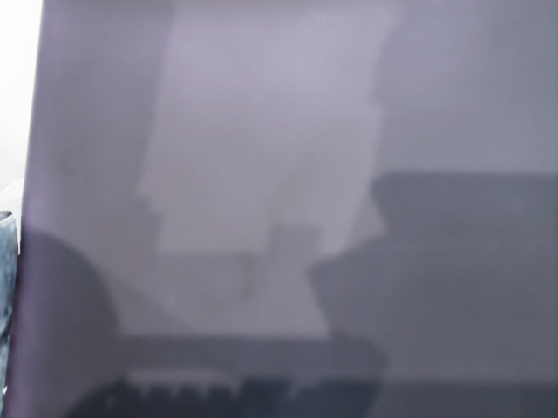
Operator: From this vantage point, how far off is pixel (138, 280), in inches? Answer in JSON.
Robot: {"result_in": 2.9}
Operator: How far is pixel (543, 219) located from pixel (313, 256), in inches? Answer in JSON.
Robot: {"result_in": 1.1}
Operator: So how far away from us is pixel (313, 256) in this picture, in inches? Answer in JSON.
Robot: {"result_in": 2.9}
